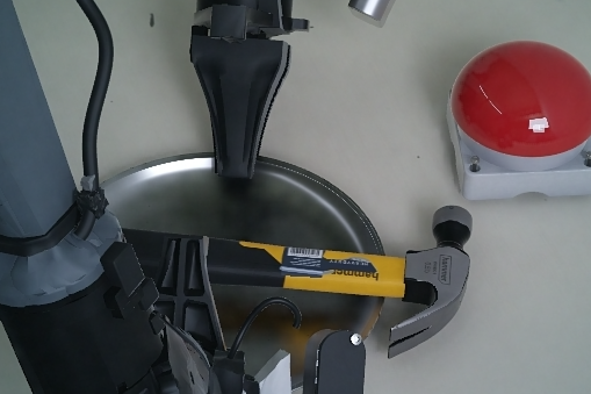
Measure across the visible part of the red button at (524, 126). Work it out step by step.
True size ≈ 9.1 cm
Edge pixels: (520, 40), (527, 191)
Apparent size = √((527 − 520)² + (191 − 40)²) = 151 px
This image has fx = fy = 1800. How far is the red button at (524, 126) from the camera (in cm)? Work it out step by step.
Distance = focal length × true size ÷ apparent size = 1800 × 9.1 ÷ 151 = 108.5 cm
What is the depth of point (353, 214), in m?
1.061
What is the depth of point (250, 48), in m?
1.058
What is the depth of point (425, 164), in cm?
111.2
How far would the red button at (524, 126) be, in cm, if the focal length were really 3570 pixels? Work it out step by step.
Distance = focal length × true size ÷ apparent size = 3570 × 9.1 ÷ 151 = 215.1 cm
